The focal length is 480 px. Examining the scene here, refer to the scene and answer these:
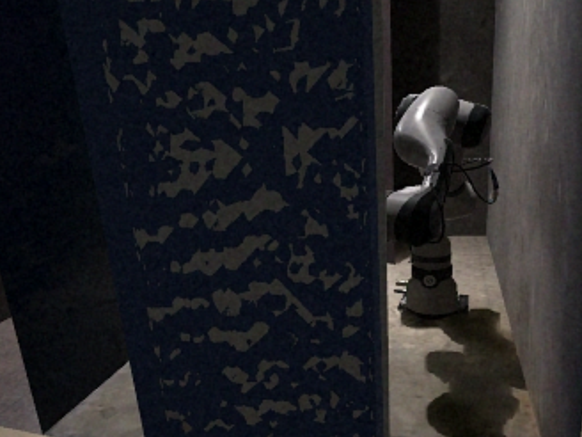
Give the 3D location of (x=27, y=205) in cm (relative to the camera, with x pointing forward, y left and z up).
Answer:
(104.0, 60.0, 3.0)

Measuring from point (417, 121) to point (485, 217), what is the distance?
1478 millimetres

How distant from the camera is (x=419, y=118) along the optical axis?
106.8 cm

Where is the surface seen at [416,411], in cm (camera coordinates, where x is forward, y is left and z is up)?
(108.3, -27.8, -43.4)

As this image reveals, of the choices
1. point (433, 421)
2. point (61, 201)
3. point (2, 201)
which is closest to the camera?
point (2, 201)

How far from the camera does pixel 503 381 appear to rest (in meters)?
1.186

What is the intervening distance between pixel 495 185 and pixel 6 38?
3.789ft

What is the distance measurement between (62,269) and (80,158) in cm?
29.1

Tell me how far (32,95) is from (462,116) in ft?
3.235

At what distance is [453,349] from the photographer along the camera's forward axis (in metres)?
1.350

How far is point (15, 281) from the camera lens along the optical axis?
0.996m

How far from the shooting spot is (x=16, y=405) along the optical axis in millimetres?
1175

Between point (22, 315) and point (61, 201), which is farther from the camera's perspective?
point (61, 201)

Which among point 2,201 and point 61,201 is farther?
point 61,201

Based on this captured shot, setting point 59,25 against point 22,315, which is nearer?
point 22,315

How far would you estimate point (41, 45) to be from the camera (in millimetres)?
1103

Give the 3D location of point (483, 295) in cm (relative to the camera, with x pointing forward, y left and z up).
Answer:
(169.7, -64.5, -26.8)

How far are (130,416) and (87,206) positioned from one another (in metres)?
0.552

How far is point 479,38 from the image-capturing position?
222.6 centimetres

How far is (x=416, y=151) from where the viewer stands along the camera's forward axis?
1.044 metres

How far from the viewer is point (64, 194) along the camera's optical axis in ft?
3.789

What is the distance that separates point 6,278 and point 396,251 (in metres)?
1.691

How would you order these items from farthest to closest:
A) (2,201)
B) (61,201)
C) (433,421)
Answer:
(61,201)
(433,421)
(2,201)
